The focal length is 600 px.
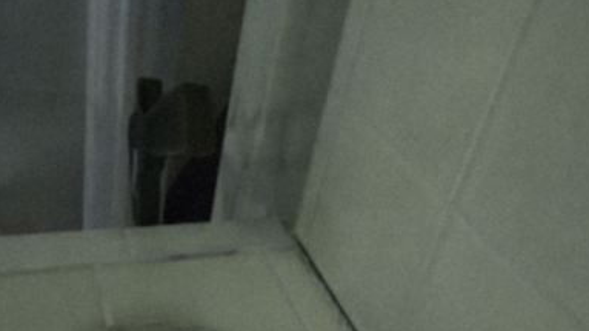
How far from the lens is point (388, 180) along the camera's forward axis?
32.5 cm

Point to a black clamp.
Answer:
(189, 136)

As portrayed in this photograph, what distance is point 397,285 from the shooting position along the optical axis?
32.1cm

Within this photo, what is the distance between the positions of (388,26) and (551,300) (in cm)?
15.7

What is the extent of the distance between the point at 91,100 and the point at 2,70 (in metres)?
0.195

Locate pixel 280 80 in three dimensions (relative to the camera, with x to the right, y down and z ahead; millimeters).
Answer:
(-10, -60, 433)

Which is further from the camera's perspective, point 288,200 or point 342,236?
point 288,200

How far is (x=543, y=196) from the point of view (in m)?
0.235

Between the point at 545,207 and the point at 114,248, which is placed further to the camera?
the point at 114,248

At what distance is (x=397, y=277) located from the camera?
321 mm

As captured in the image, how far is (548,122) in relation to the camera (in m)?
0.232

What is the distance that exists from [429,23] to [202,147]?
0.426 ft

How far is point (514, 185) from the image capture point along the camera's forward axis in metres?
0.248

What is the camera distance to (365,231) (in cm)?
34.7

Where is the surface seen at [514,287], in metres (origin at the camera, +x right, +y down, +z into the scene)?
(0.087, 0.049, 0.250)

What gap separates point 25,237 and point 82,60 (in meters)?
1.031

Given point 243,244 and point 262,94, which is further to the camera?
point 262,94

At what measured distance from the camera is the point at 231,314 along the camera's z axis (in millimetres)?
347
